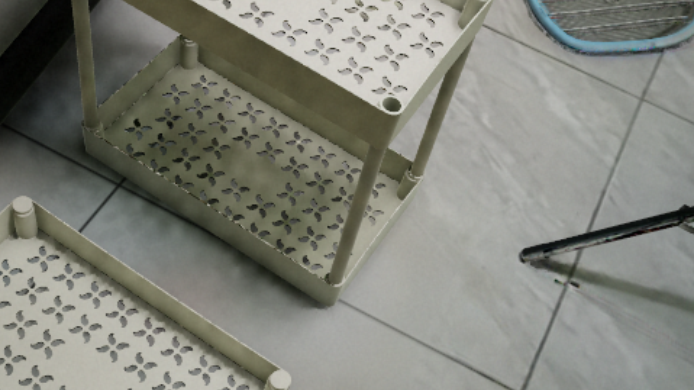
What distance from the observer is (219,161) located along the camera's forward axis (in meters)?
1.08

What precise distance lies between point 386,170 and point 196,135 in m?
0.23

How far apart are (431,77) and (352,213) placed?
0.503ft

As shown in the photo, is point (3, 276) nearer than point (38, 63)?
Yes

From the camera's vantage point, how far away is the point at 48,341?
2.992 ft

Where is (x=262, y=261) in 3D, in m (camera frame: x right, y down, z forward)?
(-0.091, 0.072, 1.001)

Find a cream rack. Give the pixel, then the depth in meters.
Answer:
(319, 103), 0.772 meters

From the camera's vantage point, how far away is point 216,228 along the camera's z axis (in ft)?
3.31

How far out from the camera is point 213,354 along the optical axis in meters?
0.93

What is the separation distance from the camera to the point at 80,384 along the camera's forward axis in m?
0.89

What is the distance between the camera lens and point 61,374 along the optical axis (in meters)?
0.90

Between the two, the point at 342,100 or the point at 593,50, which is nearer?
the point at 342,100

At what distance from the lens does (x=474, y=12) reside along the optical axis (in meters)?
0.85

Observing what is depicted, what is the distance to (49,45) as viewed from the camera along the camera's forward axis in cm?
103.3

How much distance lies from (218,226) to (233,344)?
0.495ft

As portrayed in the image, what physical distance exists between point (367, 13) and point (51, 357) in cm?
45.3

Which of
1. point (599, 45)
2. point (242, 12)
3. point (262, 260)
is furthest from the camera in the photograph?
point (599, 45)

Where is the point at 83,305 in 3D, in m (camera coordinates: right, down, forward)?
(-0.270, 0.113, 0.941)
